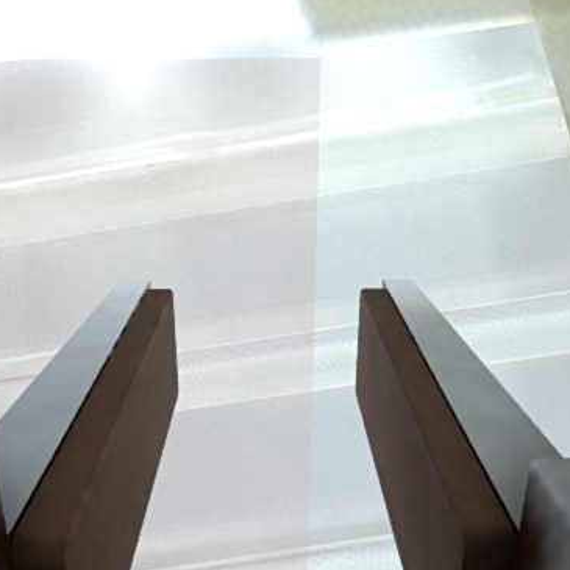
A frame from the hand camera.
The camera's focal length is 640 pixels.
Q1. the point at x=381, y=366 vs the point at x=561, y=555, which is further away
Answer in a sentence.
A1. Comparing the point at x=381, y=366 with the point at x=561, y=555, the object at greater depth is the point at x=381, y=366.

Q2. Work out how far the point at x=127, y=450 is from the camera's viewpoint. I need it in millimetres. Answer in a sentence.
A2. The point at x=127, y=450 sits 53 millimetres from the camera.

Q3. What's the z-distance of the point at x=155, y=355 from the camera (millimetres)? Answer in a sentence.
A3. Seen from the camera, the point at x=155, y=355 lies at a depth of 67 millimetres.

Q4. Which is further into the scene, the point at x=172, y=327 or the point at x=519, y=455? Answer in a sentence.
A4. In this photo, of the point at x=172, y=327 and the point at x=519, y=455, the more distant one is the point at x=172, y=327.

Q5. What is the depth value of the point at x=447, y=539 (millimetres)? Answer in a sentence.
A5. The distance between the camera and the point at x=447, y=539 comes out to 41 millimetres.

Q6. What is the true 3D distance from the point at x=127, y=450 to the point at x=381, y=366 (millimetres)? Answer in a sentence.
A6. Between the point at x=127, y=450 and the point at x=381, y=366, the distance is 26 millimetres.

